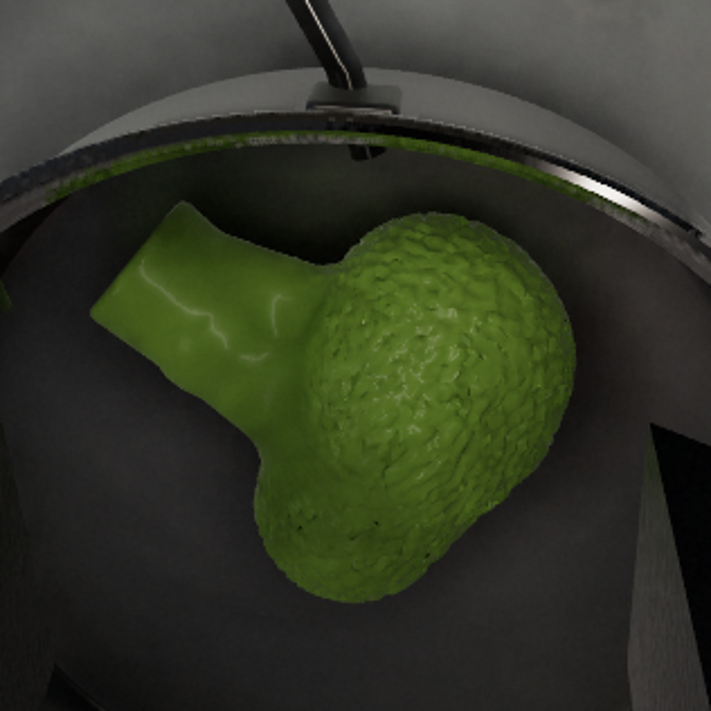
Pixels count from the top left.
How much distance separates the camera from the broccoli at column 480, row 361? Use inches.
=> 4.7 in
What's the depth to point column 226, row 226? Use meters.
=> 0.136 m
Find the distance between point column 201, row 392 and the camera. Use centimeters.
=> 12.8 cm
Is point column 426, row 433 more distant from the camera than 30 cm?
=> No
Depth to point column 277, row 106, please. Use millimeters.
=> 111 mm
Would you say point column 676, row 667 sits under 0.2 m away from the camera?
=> Yes
